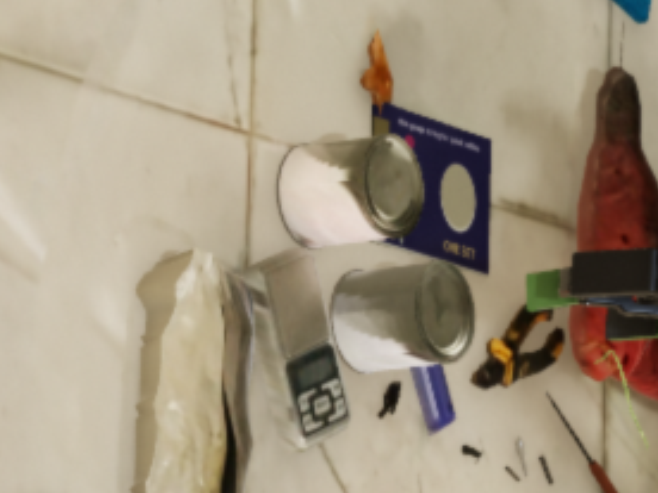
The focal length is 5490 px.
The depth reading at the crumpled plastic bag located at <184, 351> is 331 cm.
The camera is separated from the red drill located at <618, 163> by 368 cm.
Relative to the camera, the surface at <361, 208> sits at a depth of 341 cm.
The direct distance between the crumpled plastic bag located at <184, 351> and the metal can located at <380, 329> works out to 19 cm.
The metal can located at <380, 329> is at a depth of 345 cm.
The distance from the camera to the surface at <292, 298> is 342 cm.
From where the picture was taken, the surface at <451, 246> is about 359 cm away.
